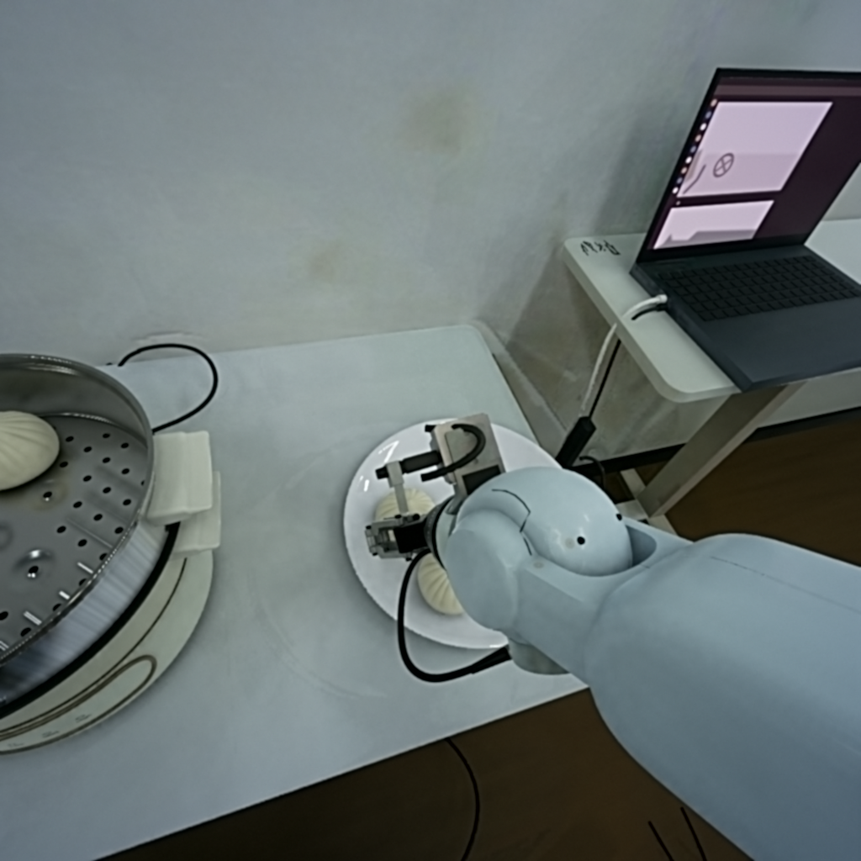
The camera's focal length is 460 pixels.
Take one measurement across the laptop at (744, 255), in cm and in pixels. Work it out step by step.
Physical size ~ 37.7 cm
Edges: (744, 68), (744, 392)
Size in pixels = 392 - 68 = 324 px
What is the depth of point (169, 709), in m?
0.443
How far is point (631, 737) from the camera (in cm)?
16.8
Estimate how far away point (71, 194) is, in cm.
52.7
